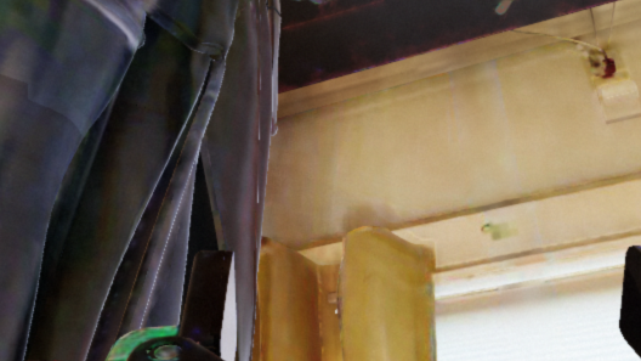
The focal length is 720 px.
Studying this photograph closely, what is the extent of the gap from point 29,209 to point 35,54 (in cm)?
8.7

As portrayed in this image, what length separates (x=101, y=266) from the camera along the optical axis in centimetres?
37.3

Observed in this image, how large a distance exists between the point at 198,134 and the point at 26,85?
13.0 centimetres

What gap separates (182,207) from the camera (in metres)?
0.46

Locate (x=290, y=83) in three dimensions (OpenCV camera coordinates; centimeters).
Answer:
(-6.1, -19.6, 144.5)

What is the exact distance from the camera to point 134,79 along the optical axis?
471mm

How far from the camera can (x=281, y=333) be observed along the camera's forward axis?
1301mm

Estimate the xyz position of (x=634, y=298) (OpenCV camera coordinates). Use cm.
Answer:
(6.7, 2.5, 15.8)

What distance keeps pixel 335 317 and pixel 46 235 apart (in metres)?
1.16

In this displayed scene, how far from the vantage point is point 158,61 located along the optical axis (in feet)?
1.60

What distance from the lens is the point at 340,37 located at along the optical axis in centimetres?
133.7

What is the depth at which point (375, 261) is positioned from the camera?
53.07 inches

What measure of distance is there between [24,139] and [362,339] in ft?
3.19

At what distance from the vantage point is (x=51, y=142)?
374mm

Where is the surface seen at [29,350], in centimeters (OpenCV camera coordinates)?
(-13.5, 7.8, 33.7)

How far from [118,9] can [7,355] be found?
234mm

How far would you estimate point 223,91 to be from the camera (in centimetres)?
58.7
